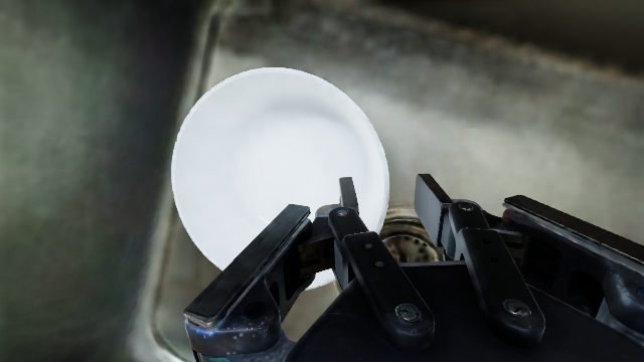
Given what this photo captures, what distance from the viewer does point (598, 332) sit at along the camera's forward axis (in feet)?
0.243

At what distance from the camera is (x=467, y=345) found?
0.072 meters

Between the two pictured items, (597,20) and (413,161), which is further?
(413,161)

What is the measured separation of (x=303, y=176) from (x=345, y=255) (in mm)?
156

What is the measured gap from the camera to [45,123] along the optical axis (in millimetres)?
165

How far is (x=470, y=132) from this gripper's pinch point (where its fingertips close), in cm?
10.1

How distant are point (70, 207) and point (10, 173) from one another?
4.2cm

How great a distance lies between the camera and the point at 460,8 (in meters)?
0.190

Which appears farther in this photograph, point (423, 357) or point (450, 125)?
point (450, 125)

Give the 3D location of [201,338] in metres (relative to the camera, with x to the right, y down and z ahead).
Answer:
(-0.029, 0.038, 0.077)

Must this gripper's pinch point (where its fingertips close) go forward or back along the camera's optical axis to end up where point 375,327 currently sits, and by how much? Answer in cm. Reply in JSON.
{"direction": "back", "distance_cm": 9.5}

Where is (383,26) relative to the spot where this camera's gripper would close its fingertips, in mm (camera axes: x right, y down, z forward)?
(11, -116, 55)

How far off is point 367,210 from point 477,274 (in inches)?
5.47

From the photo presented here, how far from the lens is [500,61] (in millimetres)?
216

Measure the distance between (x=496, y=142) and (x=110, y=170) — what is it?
0.268 m

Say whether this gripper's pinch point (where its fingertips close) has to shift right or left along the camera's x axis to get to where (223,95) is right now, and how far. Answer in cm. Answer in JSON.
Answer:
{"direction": "left", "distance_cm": 9.6}

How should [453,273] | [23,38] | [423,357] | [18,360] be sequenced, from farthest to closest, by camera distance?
[18,360] → [23,38] → [453,273] → [423,357]

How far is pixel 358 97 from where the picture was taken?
241 millimetres

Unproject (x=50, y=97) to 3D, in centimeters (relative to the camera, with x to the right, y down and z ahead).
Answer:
(-13.9, -4.3, 16.3)

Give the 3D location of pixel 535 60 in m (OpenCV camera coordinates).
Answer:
(0.142, -0.080, 0.211)

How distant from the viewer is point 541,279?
119mm

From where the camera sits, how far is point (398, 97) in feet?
0.770

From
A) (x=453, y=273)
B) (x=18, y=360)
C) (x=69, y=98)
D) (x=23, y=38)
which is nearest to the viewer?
(x=453, y=273)

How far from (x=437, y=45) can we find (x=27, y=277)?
296 mm

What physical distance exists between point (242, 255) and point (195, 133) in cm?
14.3

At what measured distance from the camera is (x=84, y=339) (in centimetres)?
24.3
